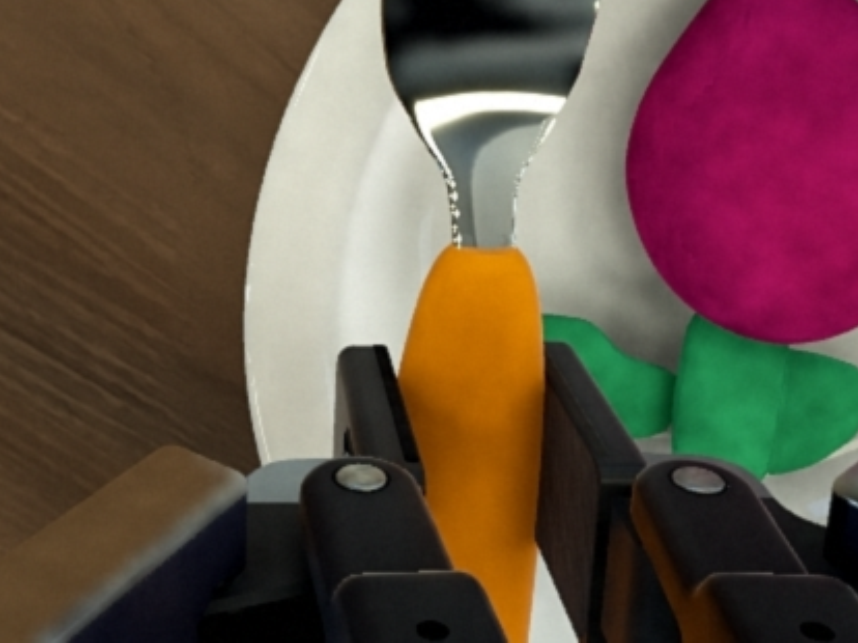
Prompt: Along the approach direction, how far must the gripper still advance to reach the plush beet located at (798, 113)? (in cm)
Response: 7.1 cm

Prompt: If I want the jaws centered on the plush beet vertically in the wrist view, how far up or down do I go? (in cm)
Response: 2.4 cm up

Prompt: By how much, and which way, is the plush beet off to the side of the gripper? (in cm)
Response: 7.6 cm right

